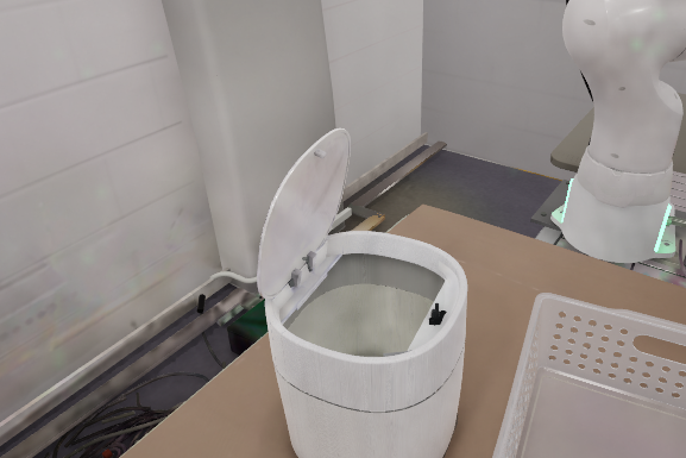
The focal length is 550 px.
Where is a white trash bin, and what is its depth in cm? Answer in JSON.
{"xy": [352, 363], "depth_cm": 32.6}
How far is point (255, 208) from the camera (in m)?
1.830
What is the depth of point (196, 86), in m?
1.608
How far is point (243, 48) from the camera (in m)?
1.601
